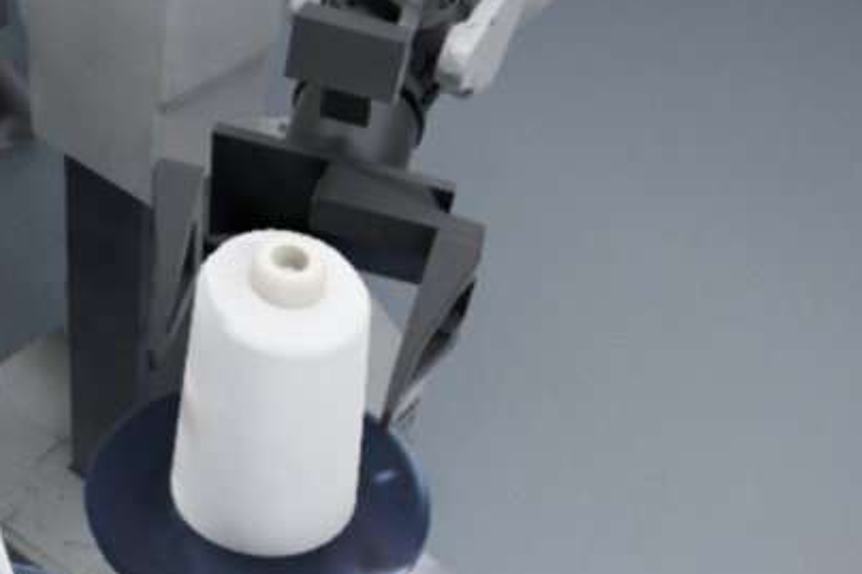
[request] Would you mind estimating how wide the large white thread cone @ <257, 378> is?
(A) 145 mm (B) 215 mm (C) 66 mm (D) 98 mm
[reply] (C)
